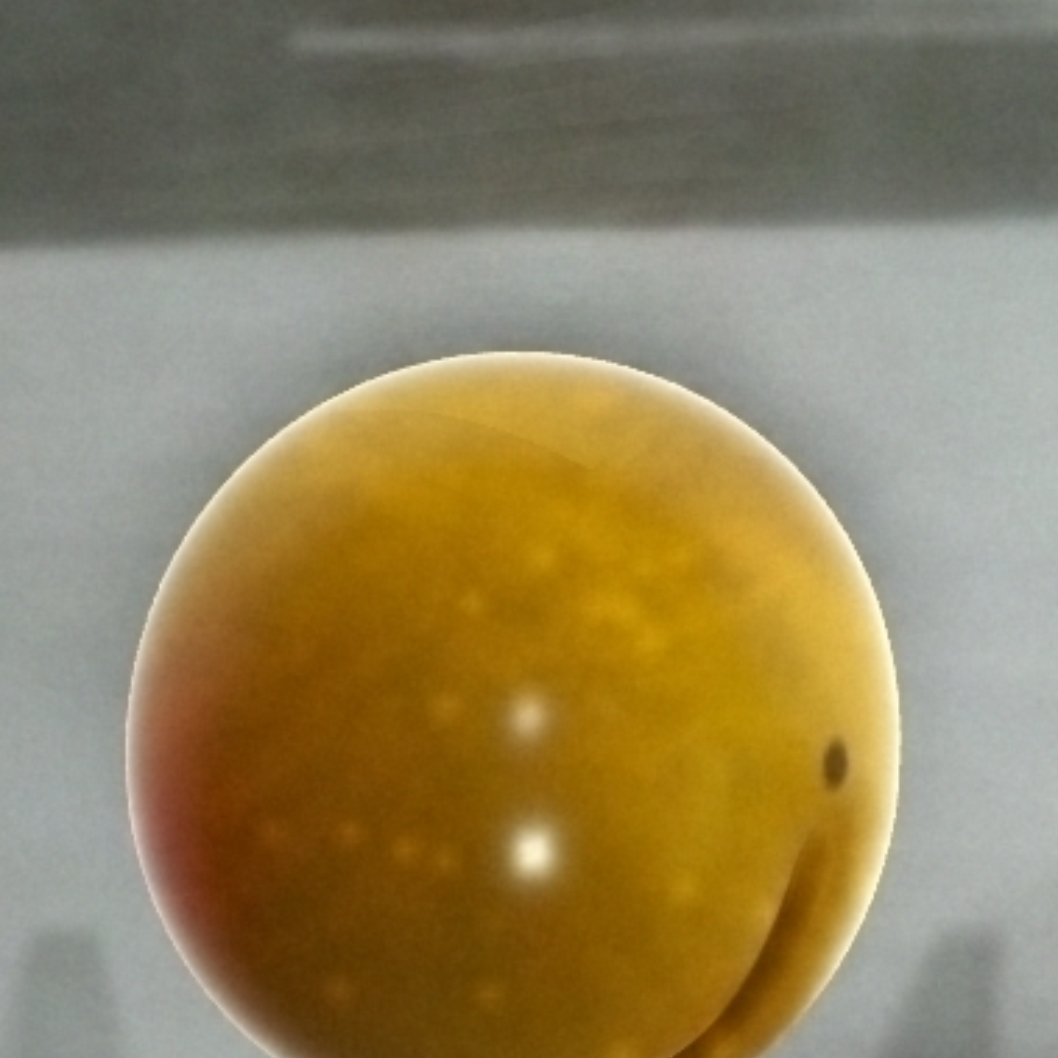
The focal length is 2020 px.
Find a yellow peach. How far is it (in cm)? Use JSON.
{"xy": [397, 685], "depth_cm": 13.0}
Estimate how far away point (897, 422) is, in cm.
18.0
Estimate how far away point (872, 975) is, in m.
0.218
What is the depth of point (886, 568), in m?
0.189
